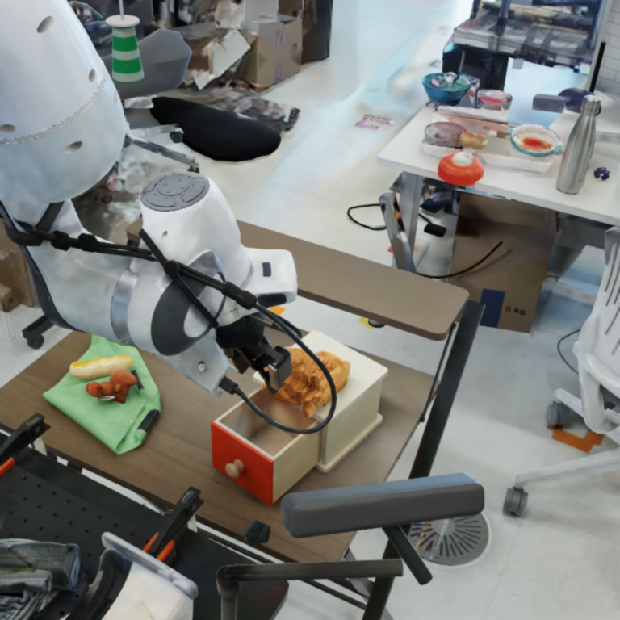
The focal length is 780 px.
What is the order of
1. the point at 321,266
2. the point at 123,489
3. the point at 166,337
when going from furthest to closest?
the point at 123,489
the point at 321,266
the point at 166,337

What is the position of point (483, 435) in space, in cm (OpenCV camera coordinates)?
(49.0, 35.6, 221.8)

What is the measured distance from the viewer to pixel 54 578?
2.908 ft

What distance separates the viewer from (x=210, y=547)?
98.1 cm

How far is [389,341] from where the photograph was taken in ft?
8.328

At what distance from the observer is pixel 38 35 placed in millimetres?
507

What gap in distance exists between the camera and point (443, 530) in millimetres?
1952

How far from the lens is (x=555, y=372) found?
2443mm

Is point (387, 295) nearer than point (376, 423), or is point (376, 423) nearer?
point (376, 423)

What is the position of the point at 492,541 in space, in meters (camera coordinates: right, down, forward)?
(0.451, 0.571, 1.933)

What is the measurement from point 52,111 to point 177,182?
0.771 feet

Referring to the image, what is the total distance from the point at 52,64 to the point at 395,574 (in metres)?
0.491

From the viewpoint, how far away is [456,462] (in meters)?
2.135

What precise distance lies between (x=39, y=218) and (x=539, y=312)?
2241 mm

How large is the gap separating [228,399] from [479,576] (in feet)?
3.011

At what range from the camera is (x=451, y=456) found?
2150 millimetres

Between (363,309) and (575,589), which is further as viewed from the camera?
(575,589)
